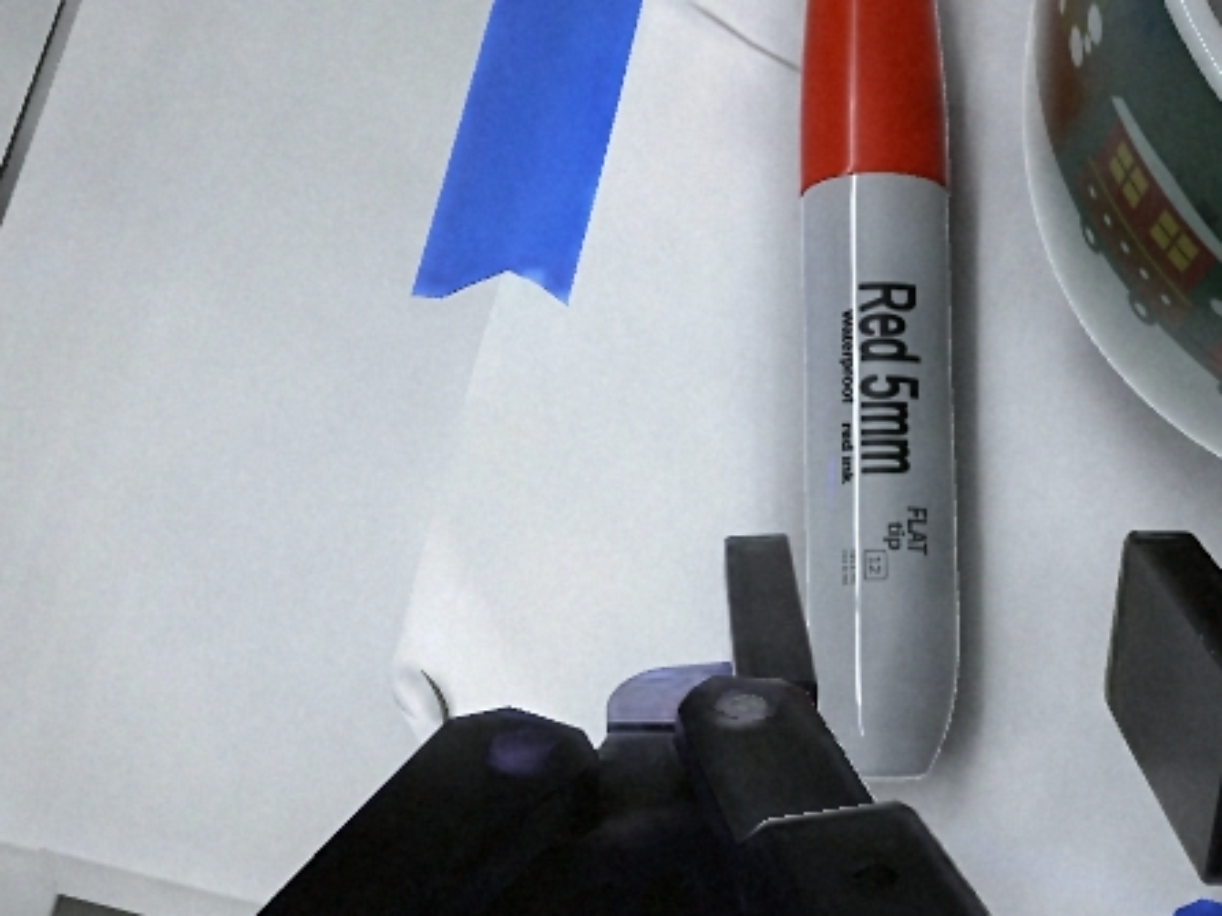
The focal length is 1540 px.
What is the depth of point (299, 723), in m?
0.227
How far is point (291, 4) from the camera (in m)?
0.249
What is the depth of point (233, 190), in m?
0.243
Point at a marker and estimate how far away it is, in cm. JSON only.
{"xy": [859, 375], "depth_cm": 21.9}
